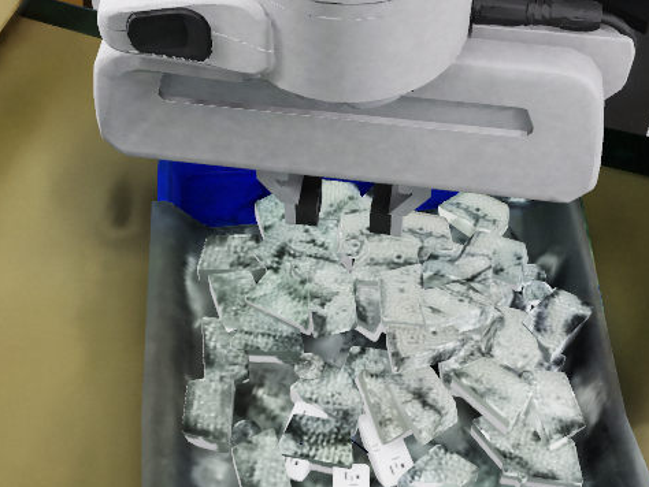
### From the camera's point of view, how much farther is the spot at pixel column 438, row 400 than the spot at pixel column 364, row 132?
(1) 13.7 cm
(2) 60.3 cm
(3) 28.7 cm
1

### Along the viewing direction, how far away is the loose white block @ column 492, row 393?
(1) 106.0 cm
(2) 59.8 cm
2

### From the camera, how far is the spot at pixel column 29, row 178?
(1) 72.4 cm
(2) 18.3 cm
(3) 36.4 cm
1

